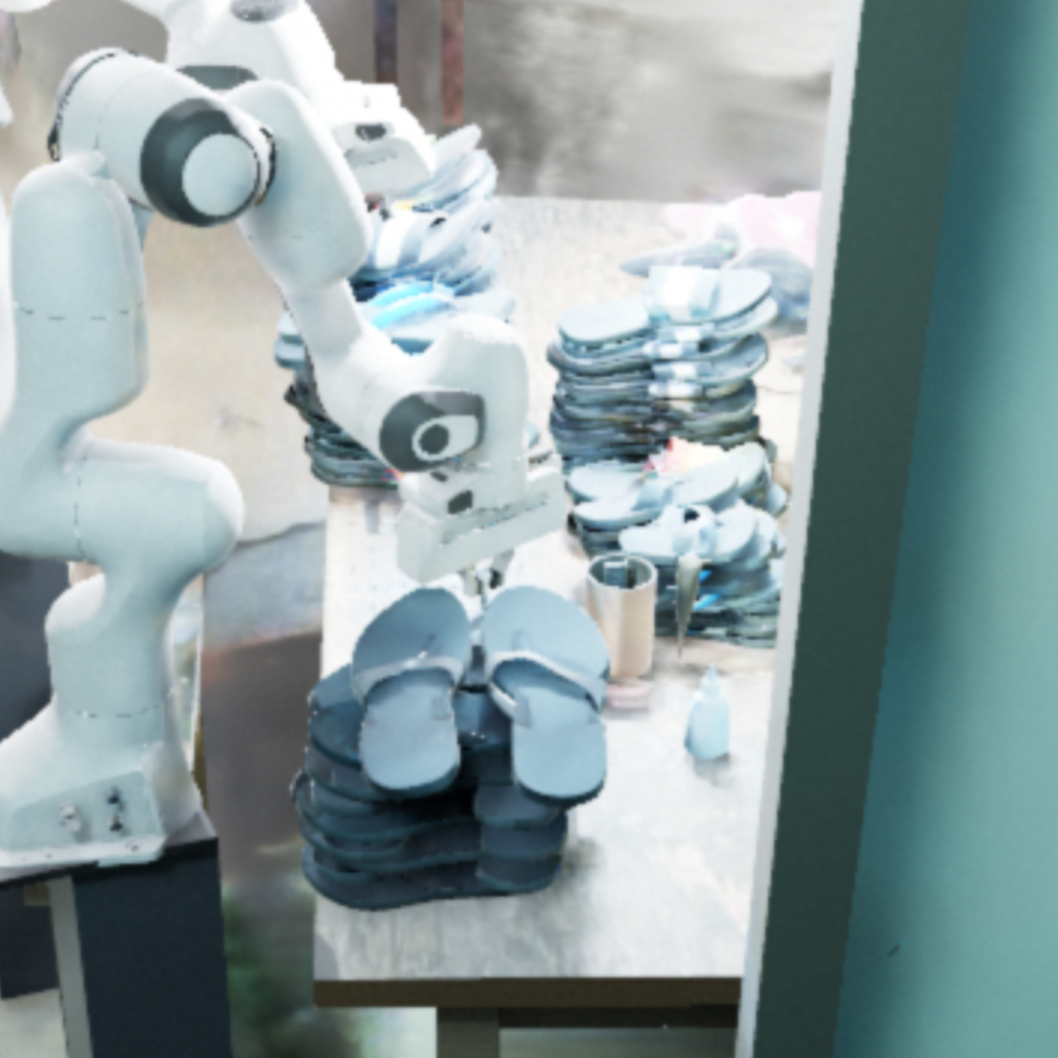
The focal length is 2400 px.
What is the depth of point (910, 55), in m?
1.60
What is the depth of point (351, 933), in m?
2.22
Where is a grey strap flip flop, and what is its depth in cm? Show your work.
Location: (398, 730)
Edge pixels: (353, 693), (456, 693)
Size in pixels = 456 − 353 = 103 px
Actual size ≈ 9.3 cm
Distance = focal length × actual size ÷ size in pixels = 2400 × 9.3 ÷ 103 = 216.7 cm
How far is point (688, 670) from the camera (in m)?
2.64
